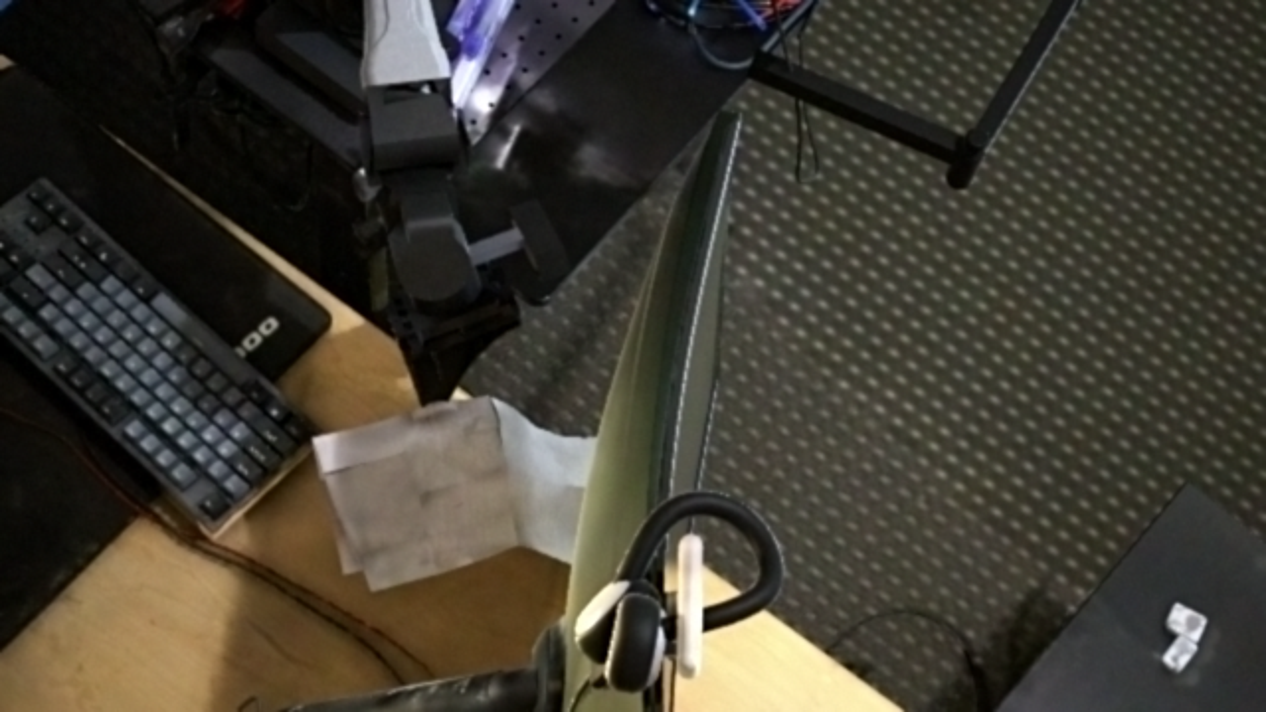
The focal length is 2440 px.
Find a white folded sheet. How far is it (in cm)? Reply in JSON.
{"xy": [446, 489], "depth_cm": 199.9}
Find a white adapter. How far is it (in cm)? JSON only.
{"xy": [1189, 635], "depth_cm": 244.4}
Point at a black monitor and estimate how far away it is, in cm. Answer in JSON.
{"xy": [655, 566], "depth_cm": 159.0}
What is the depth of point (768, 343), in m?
3.073
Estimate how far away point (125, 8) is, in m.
3.202
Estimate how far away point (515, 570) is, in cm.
209.0
